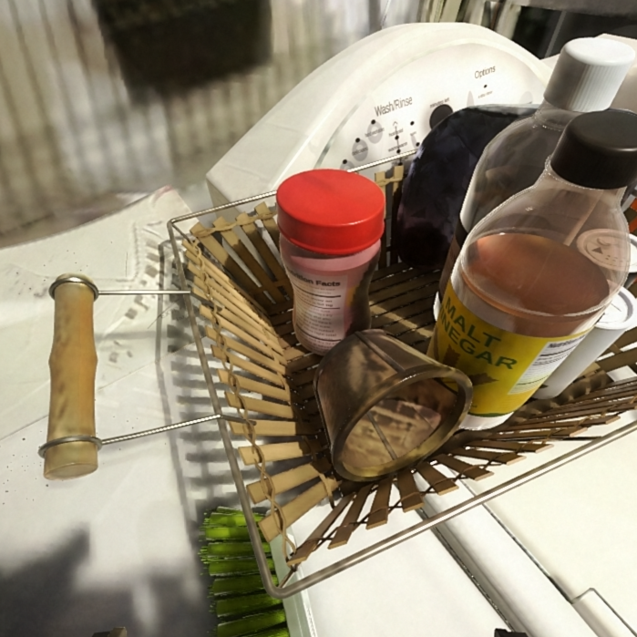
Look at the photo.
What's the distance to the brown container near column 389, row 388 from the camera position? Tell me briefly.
18.1 cm, roughly.
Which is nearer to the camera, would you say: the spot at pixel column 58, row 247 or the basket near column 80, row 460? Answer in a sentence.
It's the basket near column 80, row 460.
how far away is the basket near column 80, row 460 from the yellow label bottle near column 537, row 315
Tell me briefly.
About 19.8 cm apart.
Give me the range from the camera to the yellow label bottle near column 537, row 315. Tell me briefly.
Roughly 15.9 cm.
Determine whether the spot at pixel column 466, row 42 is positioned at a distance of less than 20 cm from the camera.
Nope.
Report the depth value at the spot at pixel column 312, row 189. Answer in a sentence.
Its depth is about 22.8 cm.
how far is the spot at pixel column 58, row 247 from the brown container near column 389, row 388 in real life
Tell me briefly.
Roughly 32.3 cm.
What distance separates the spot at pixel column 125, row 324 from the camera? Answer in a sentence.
I'd say 31.1 cm.
